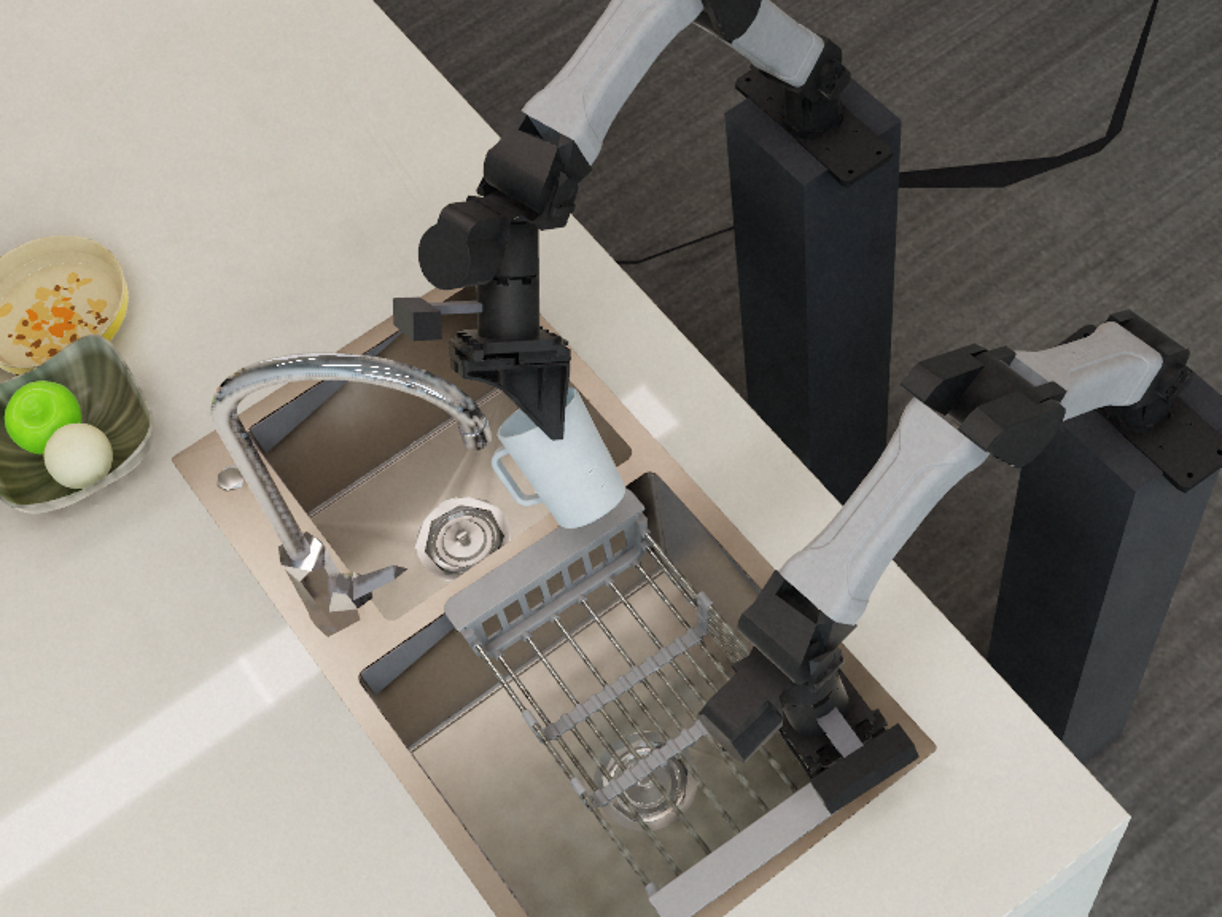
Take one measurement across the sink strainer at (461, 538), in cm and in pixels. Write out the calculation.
Real span: about 8.4 cm
Edge pixels: (432, 558), (492, 518)
Apparent span = sqrt((492 - 432)^2 + (558 - 518)^2) = 72 px
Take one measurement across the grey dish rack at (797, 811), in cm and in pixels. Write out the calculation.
Real span: about 39.5 cm
Edge pixels: (533, 542), (762, 864)
Apparent span = sqrt((762 - 533)^2 + (864 - 542)^2) = 395 px
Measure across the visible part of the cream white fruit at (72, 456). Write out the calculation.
Real span: about 6.8 cm
Edge pixels: (44, 456), (112, 456)
Apparent span = 112 - 44 = 68 px
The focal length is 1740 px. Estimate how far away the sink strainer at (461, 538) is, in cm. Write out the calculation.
Depth = focal length * real span / apparent span = 1740 * 8.4 / 72 = 203.0 cm
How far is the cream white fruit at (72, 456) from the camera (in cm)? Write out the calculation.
Depth = focal length * real span / apparent span = 1740 * 6.8 / 68 = 174.0 cm
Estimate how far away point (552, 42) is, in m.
3.21
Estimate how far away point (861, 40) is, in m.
3.12
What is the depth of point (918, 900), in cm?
153.3
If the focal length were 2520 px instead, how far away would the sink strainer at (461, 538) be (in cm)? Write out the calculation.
Depth = focal length * real span / apparent span = 2520 * 8.4 / 72 = 294.0 cm
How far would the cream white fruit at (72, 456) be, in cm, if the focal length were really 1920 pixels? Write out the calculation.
Depth = focal length * real span / apparent span = 1920 * 6.8 / 68 = 192.0 cm
